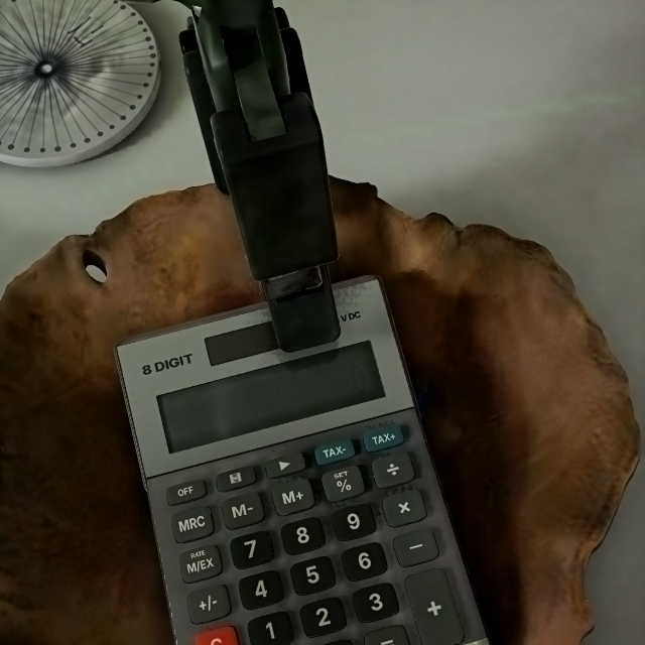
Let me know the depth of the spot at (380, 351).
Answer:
The camera is 35.9 cm from the spot at (380, 351).
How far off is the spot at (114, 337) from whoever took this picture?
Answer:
The depth is 37.2 cm.
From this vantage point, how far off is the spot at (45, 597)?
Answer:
It's 33.8 cm away.
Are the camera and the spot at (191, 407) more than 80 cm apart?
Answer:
nope
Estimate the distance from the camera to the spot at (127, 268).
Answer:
About 37.2 cm.
